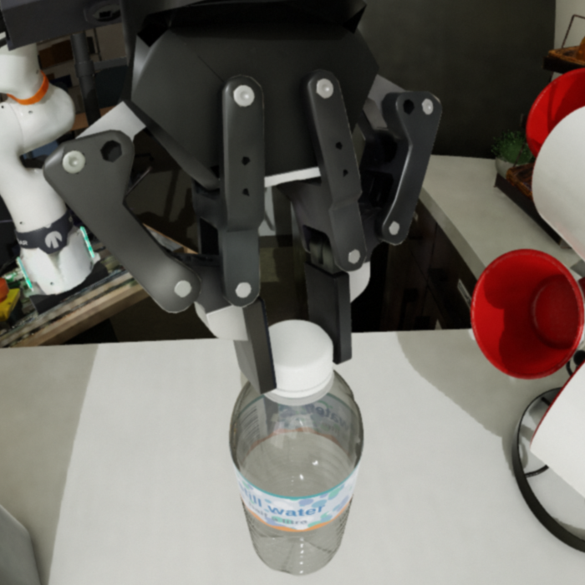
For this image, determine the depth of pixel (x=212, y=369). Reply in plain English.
From where the picture was taken, pixel (x=212, y=369) is about 0.451 meters away.
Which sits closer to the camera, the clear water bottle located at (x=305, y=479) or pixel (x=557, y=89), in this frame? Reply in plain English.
For the clear water bottle located at (x=305, y=479) versus pixel (x=557, y=89), closer to the camera is the clear water bottle located at (x=305, y=479).
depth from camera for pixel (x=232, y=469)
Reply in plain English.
The distance between the camera and pixel (x=232, y=469) comes out to 0.346 meters.
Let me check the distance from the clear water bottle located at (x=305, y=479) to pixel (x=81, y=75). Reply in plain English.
Between the clear water bottle located at (x=305, y=479) and pixel (x=81, y=75), the distance is 1.108 meters.
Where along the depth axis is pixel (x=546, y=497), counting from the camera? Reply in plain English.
From where the picture was taken, pixel (x=546, y=497) is about 0.304 meters away.
